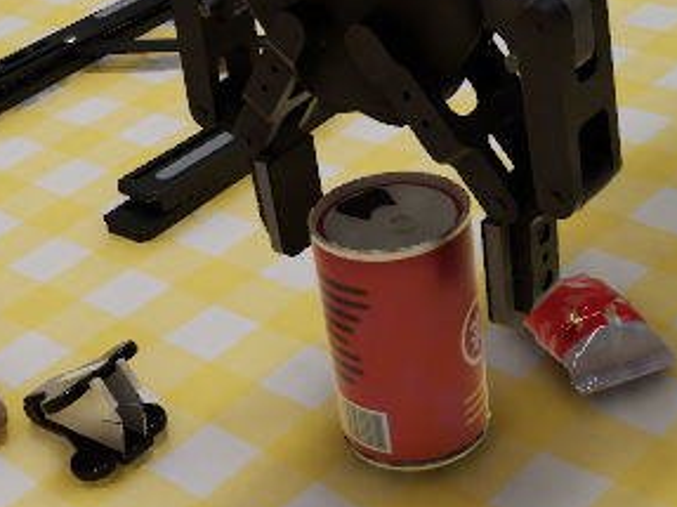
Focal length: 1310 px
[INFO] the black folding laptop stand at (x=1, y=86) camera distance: 728 millimetres
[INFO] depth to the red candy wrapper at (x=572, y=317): 464 millimetres
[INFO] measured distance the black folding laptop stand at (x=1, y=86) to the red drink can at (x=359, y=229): 386 millimetres
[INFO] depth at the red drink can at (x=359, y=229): 407 millimetres
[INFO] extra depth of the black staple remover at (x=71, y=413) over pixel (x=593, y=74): 119 millimetres
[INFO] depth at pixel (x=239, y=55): 434 millimetres
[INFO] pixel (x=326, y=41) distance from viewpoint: 377 millimetres
